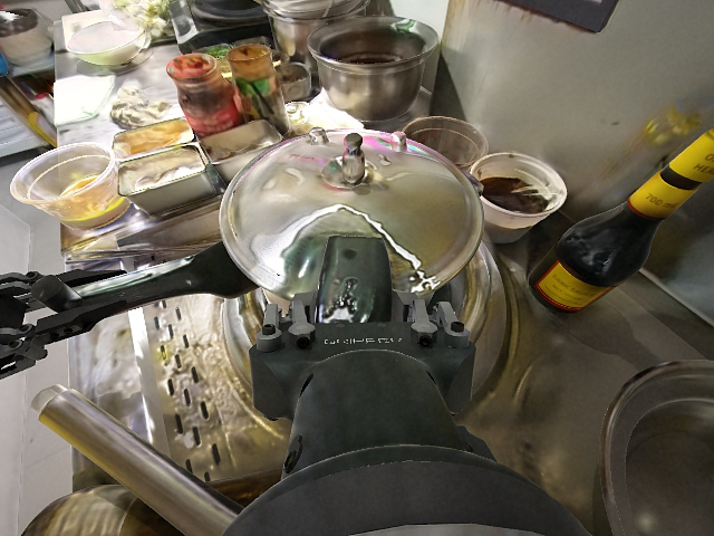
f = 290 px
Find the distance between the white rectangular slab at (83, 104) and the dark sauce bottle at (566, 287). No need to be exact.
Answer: Somewhere around 111 centimetres.
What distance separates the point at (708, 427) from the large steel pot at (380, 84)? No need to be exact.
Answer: Just about 70 centimetres.
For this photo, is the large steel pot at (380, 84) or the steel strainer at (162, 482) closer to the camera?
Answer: The steel strainer, I think.
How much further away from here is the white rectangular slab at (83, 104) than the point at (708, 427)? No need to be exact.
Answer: The white rectangular slab at (83, 104) is farther by 38 centimetres.
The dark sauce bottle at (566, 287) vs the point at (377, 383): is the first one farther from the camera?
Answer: yes
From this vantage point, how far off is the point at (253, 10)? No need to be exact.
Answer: Somewhere near 88 centimetres.
